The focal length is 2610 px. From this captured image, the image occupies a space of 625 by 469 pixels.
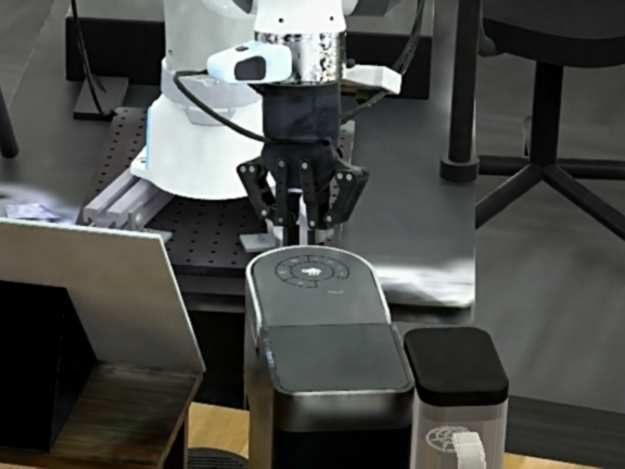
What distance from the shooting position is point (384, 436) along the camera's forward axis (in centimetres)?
219.4

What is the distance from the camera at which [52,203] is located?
3.08 meters

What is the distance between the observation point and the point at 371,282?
2366mm

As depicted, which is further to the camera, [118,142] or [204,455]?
[118,142]

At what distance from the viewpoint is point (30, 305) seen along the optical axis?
2.29 metres

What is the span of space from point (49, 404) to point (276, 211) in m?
0.35

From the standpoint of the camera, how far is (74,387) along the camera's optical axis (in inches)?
94.40

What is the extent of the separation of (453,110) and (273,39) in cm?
71.5

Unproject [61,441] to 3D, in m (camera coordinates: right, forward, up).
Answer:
(-0.222, 2.310, -0.183)

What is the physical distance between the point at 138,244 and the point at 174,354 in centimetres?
24.3

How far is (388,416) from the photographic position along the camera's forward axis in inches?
86.07

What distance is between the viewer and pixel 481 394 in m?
2.19

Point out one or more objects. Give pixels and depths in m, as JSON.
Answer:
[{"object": "container", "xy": [436, 356], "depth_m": 2.239}, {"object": "coffee machine", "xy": [304, 409], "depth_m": 2.173}]

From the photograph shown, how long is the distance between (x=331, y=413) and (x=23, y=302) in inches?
12.02

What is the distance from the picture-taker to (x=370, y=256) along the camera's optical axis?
9.774 feet

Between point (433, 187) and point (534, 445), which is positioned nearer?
point (433, 187)

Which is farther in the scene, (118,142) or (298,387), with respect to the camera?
(118,142)

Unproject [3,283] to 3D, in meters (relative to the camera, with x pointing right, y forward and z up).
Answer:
(-0.271, 2.292, -0.043)
